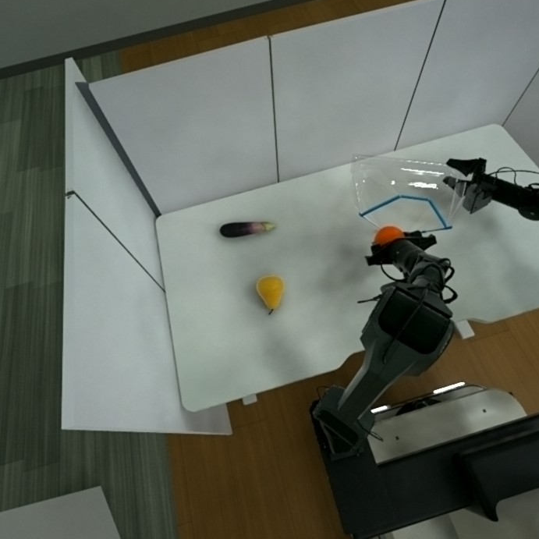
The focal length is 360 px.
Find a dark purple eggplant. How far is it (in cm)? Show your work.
Position in the image: (246, 228)
Opposite edges: (219, 231), (272, 227)
Apparent size = √((272 - 219)² + (231 - 227)²) = 53 px
True size ≈ 16.1 cm
Distance = focal length × true size / apparent size = 360 × 16.1 / 53 = 109.4 cm
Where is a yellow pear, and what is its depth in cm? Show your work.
Position in the image: (271, 299)
Opposite edges: (265, 276), (278, 303)
Apparent size = √((278 - 265)² + (303 - 276)²) = 30 px
True size ≈ 7.9 cm
Distance = focal length × true size / apparent size = 360 × 7.9 / 30 = 94.8 cm
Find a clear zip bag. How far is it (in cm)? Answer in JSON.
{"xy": [377, 193], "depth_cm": 92.6}
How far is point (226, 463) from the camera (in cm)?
143.8
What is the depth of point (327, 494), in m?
1.36
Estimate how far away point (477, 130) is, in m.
1.19
